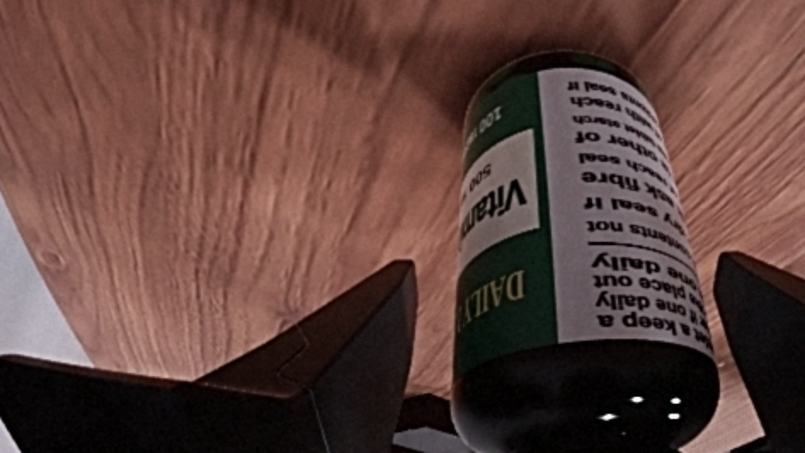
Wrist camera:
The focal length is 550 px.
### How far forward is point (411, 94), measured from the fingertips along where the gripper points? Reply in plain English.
Point (411, 94): 4.1 cm.

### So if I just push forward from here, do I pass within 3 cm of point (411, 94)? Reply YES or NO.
NO

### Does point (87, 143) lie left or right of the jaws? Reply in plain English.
Hmm, left.

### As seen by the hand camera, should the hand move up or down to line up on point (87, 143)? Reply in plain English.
Looks like up.

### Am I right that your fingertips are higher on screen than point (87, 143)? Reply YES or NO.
NO.

